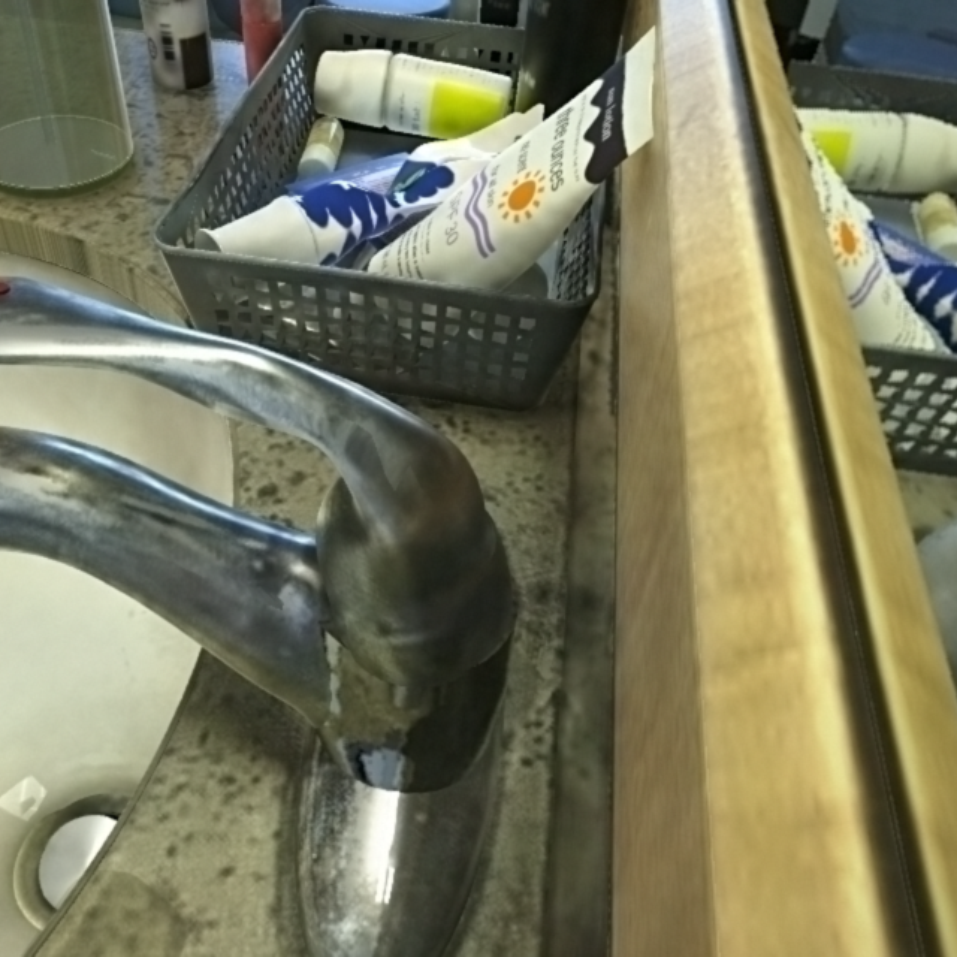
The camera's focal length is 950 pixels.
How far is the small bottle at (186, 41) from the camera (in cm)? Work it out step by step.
Actual size ≈ 3.5 cm
Edge pixels: (146, 47), (210, 39)
Size in pixels = sqrt((210 - 146)^2 + (47 - 39)^2) = 64 px
Depth = focal length * actual size / size in pixels = 950 * 3.5 / 64 = 52.0 cm
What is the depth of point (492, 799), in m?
0.24
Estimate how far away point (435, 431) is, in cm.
20.1
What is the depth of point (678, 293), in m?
0.18
